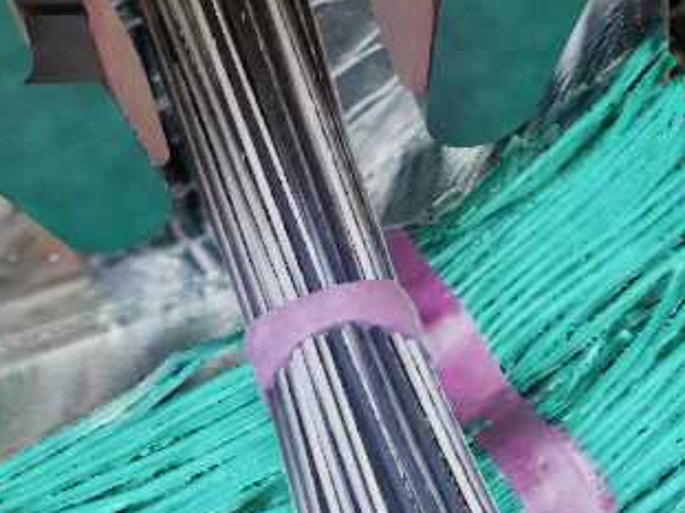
nearest to cam (the point at (397, 97)|the point at (5, 100)): the point at (5, 100)
range to the point at (349, 309): 404 mm
distance between the point at (397, 97) and the point at (133, 102): 81 mm
the point at (525, 75) camera distance: 417 mm
measured depth of the point at (208, 47): 442 mm
the point at (122, 95) depth value: 395 mm
